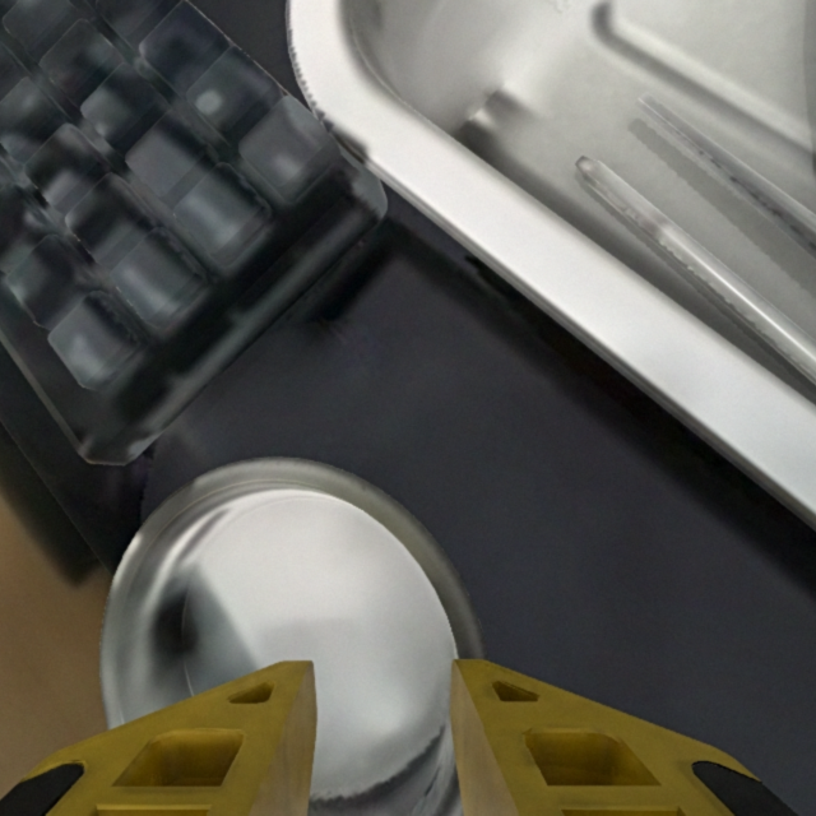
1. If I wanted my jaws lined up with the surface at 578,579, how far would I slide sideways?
Should be 0.038 m to the right.
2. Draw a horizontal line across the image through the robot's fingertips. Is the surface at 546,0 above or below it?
The surface at 546,0 appears above the robot's fingertips in the image.
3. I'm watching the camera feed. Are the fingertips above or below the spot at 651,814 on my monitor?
The fingertips appear above the spot at 651,814 in the photo.
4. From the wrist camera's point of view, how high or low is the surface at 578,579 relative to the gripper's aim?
Jog 0.005 m up.
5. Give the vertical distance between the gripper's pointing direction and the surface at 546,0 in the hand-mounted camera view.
Target offset 0.115 m up.
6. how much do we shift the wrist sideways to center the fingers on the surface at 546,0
It's 0.034 m to the right.
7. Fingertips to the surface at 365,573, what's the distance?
I estimate 0.030 m.
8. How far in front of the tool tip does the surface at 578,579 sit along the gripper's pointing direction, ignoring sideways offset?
0.021 m in the pointing direction.
